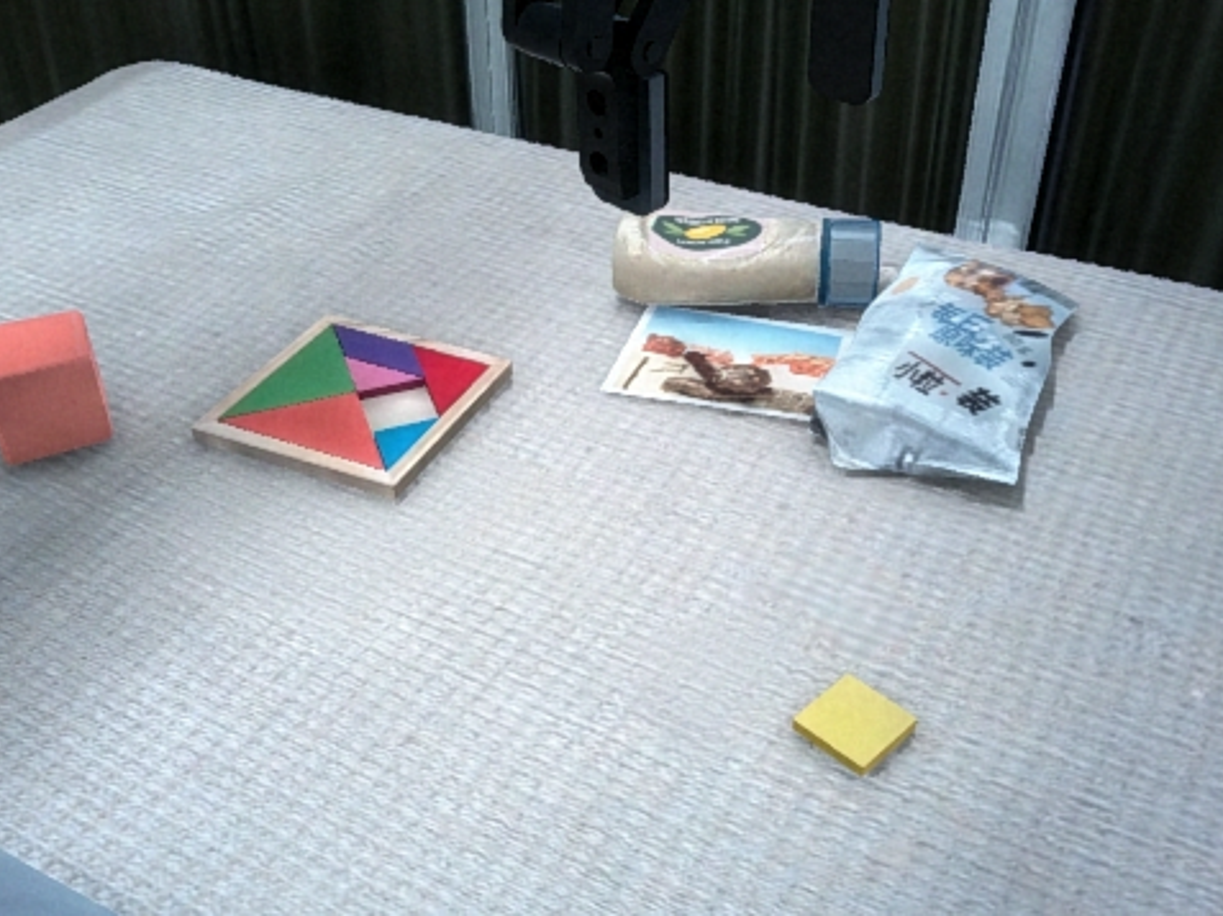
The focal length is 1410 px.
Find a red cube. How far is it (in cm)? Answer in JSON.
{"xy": [29, 411], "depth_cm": 69.7}
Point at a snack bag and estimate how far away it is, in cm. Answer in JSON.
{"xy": [934, 373], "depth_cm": 71.7}
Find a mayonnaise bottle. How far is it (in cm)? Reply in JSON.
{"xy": [708, 250], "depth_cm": 80.5}
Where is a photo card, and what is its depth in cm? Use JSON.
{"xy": [780, 368], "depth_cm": 77.4}
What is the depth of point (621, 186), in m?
0.348
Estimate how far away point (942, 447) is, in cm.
69.2
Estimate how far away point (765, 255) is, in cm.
80.2
